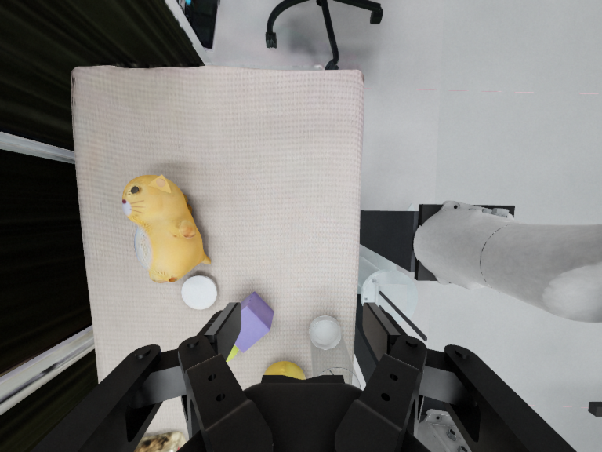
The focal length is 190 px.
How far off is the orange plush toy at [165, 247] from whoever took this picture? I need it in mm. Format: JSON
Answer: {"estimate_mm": 325}
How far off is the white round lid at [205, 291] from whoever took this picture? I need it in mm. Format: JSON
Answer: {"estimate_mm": 420}
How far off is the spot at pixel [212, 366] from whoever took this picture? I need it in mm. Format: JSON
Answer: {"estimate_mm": 69}
